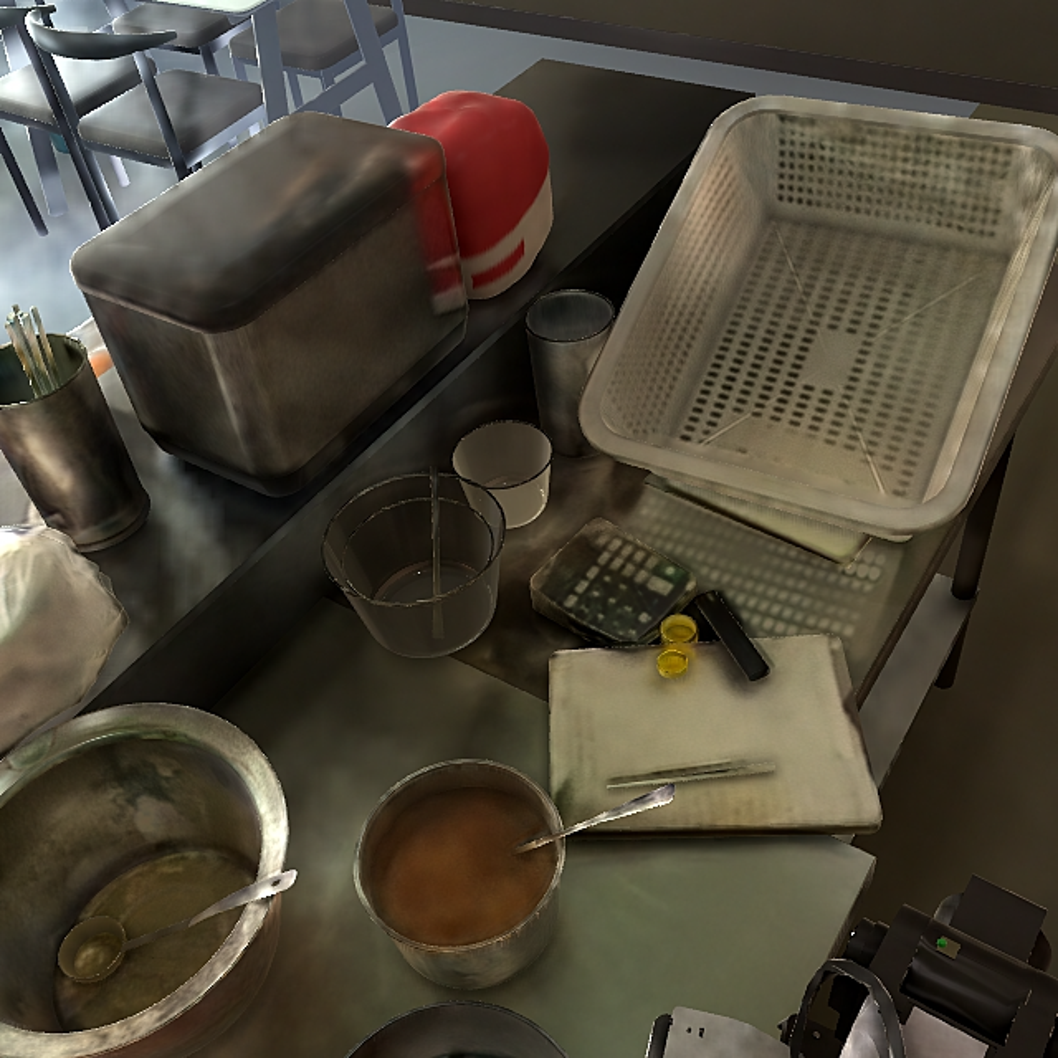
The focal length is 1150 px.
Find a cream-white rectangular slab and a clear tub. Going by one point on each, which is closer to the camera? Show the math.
Cream-white rectangular slab: at (688, 718), depth ≈ 100.3 cm
Clear tub: at (389, 523), depth ≈ 115.0 cm
Depths: 100.3 < 115.0
Closer to the camera: cream-white rectangular slab
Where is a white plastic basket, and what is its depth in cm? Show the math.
Position in the image: (911, 262)
Opposite edges: (656, 234), (1018, 360)
Size in pixels = √((1018 - 656)² + (360 - 234)²) = 383 px
Real size ≈ 38.6 cm
Distance from the camera = focal length × real size / size in pixels = 1150 × 38.6 / 383 = 115.9 cm
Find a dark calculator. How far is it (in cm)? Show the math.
Position in the image: (627, 599)
Opposite edges: (554, 555), (662, 622)
Size in pixels = √((662 - 554)² + (622 - 555)²) = 127 px
Real size ≈ 12.7 cm
Distance from the camera = focal length × real size / size in pixels = 1150 × 12.7 / 127 = 115.0 cm
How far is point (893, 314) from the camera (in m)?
1.255
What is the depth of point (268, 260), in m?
0.973
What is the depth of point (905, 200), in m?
1.258
